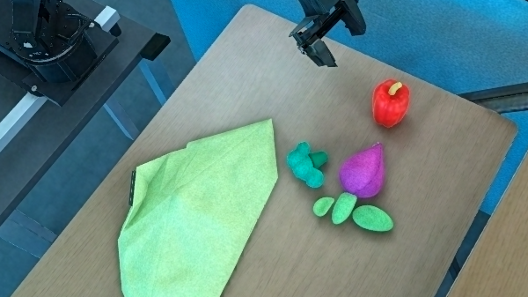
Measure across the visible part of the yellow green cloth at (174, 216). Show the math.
Real span ≈ 16.6 cm
Opposite edges: (127, 216), (259, 216)
Span in the image = 259 - 127 = 132 px
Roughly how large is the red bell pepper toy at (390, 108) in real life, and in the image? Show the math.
Real span ≈ 6.3 cm
Opposite edges: (390, 79), (390, 126)
Span in the image = 126 - 79 = 47 px
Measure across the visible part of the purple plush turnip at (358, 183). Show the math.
Real span ≈ 5.1 cm
Opposite edges: (339, 180), (381, 187)
Span in the image = sqrt((381 - 339)^2 + (187 - 180)^2) = 43 px
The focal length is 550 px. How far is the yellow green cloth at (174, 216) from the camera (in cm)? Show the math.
Distance = focal length * real span / span in the image = 550 * 16.6 / 132 = 69.2 cm
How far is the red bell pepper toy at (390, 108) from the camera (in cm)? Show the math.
Distance = focal length * real span / span in the image = 550 * 6.3 / 47 = 73.7 cm
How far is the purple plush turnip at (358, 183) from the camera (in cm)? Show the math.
Distance = focal length * real span / span in the image = 550 * 5.1 / 43 = 65.2 cm
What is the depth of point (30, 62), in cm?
76.0
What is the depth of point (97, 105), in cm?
86.1
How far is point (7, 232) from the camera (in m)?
0.847
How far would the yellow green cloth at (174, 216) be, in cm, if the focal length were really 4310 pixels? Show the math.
Distance = focal length * real span / span in the image = 4310 * 16.6 / 132 = 542.0 cm
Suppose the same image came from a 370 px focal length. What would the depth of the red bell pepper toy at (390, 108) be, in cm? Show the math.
Distance = focal length * real span / span in the image = 370 * 6.3 / 47 = 49.6 cm
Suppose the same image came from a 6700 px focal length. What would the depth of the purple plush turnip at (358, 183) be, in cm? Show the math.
Distance = focal length * real span / span in the image = 6700 * 5.1 / 43 = 794.7 cm
